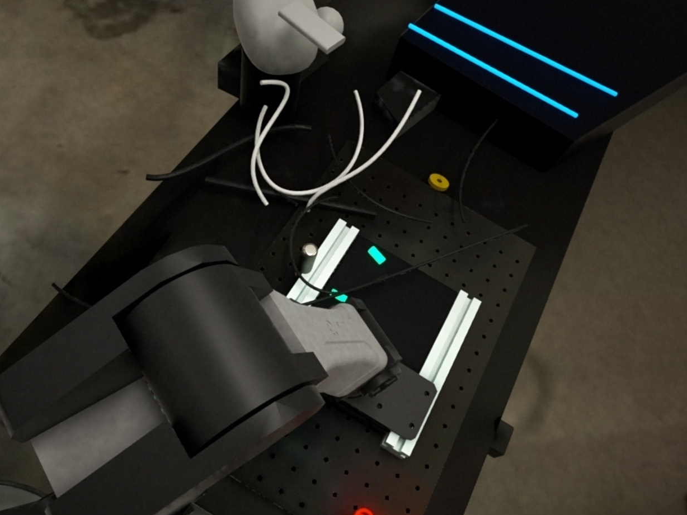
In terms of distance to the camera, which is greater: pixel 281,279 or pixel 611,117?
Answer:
Pixel 611,117.
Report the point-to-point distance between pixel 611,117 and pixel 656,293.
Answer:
Roughly 122 centimetres.
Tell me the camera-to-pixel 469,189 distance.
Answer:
Roughly 81 centimetres.
